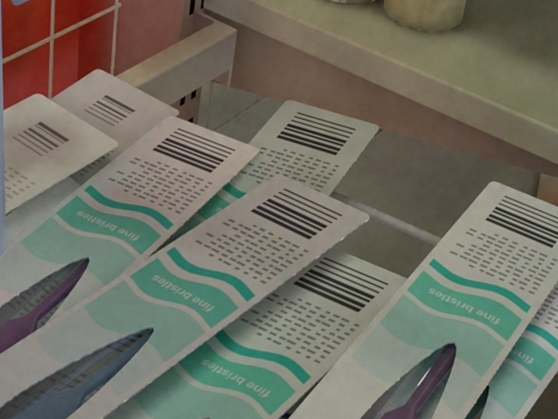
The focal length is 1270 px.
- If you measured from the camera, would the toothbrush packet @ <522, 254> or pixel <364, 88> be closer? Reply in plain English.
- Out of the toothbrush packet @ <522, 254> and pixel <364, 88>, closest to the camera is the toothbrush packet @ <522, 254>.
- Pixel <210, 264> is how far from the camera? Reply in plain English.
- Along the camera's viewing axis, pixel <210, 264> is 51.4 centimeters out.
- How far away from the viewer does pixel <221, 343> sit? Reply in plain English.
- By my estimate, pixel <221, 343> is 49.4 centimeters from the camera.
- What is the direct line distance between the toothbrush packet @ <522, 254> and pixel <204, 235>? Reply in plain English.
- The vector from the toothbrush packet @ <522, 254> to pixel <204, 235> has a length of 13.8 centimeters.
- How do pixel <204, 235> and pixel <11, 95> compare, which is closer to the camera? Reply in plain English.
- Of pixel <11, 95> and pixel <204, 235>, the one nearer the lens is pixel <204, 235>.
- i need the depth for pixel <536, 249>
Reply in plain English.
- Seen from the camera, pixel <536, 249> lies at a depth of 55.1 centimeters.
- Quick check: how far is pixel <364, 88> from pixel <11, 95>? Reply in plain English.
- A straight line from pixel <364, 88> to pixel <11, 95> would be 21.8 centimeters long.
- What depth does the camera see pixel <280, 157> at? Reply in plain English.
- Looking through the camera, pixel <280, 157> is about 60.6 centimeters away.
